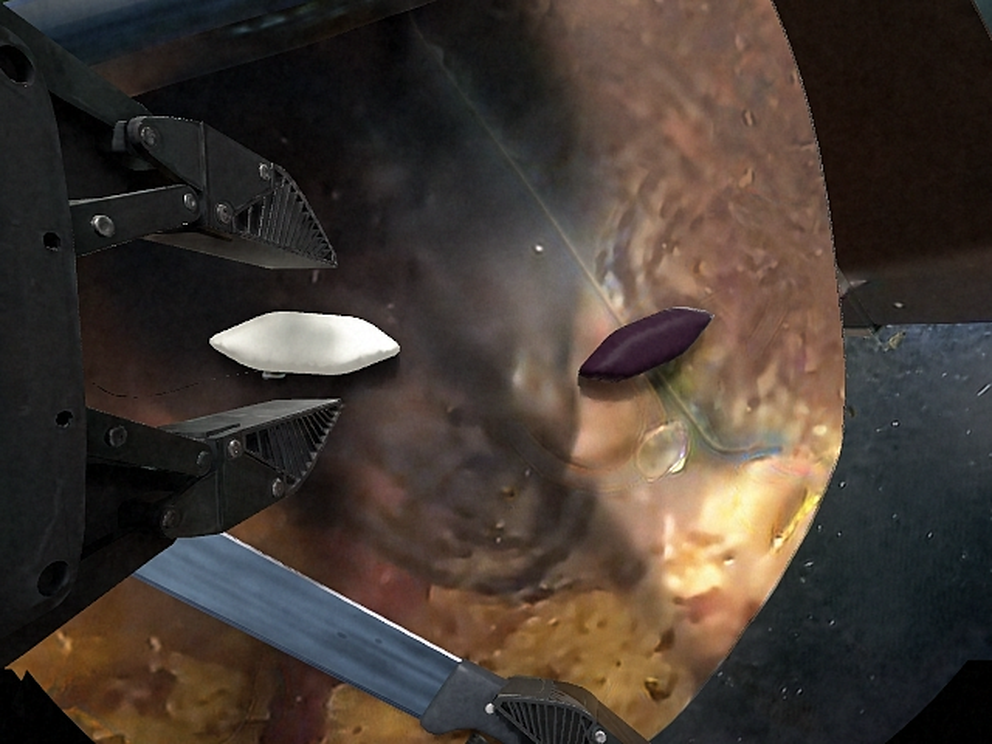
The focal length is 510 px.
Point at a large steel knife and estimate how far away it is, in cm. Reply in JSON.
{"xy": [440, 682], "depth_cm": 24.1}
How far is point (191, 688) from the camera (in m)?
0.223
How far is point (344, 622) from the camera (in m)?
0.230
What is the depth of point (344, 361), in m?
0.214
